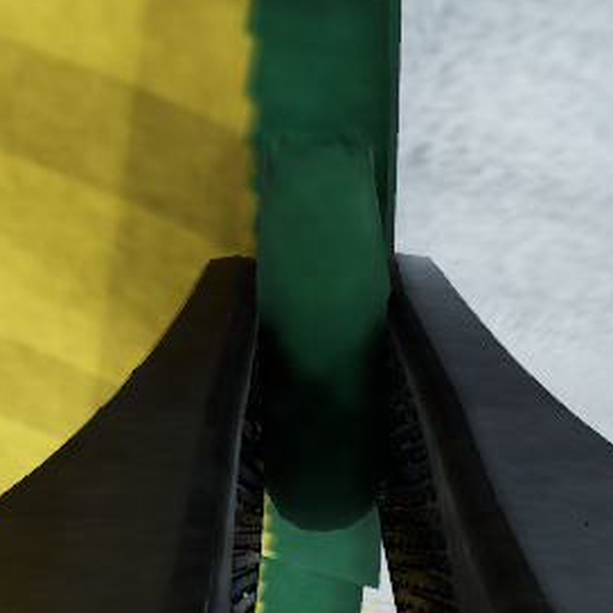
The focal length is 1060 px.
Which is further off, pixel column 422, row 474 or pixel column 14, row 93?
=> Pixel column 14, row 93, it's more distant.
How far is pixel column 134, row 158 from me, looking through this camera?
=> Looks like 11.3 centimetres.
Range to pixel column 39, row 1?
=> Estimated at 10.8 centimetres.
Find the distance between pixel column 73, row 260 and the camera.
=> Around 12.5 centimetres.
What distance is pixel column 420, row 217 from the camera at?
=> Close to 23.4 centimetres.
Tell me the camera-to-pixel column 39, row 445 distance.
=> Around 14.3 centimetres.
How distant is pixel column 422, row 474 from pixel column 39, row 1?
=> Just about 6.2 centimetres.
